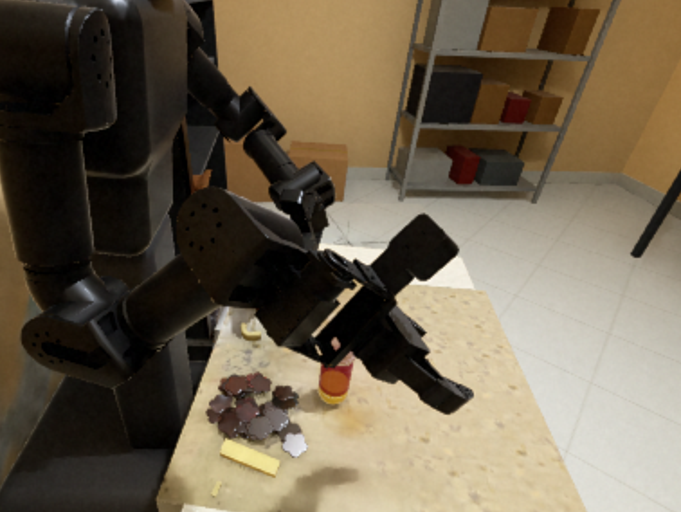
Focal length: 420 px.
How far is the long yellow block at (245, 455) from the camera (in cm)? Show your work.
Real span ≈ 9.4 cm
Edge pixels: (221, 446), (277, 469)
Apparent span = √((277 − 221)² + (469 − 446)²) = 61 px
Depth = focal length × real span ÷ apparent span = 420 × 9.4 ÷ 61 = 64.7 cm
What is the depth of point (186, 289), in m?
0.435
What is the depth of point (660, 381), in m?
1.641
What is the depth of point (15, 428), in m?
1.095
